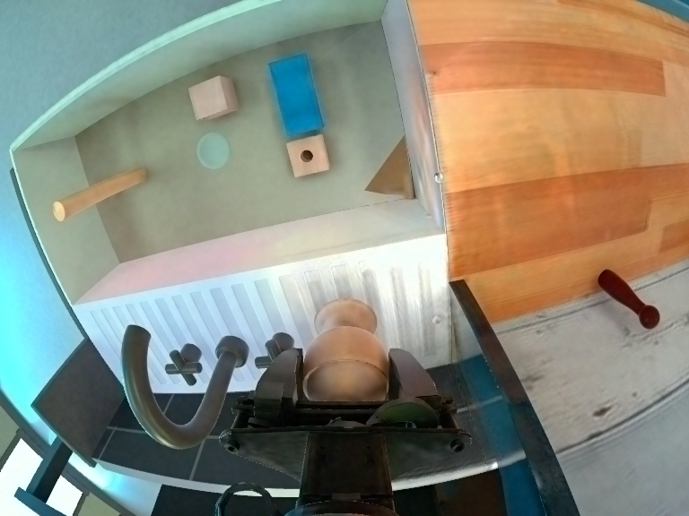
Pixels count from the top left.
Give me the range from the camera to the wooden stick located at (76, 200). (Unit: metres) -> about 0.170 metres
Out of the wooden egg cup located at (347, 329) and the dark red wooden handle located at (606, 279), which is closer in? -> the wooden egg cup
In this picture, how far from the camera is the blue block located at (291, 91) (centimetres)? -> about 21.1 centimetres
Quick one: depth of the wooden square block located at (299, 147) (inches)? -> about 9.6 inches
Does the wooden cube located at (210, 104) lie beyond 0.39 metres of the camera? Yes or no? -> no
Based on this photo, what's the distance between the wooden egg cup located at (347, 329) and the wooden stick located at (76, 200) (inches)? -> about 8.4 inches
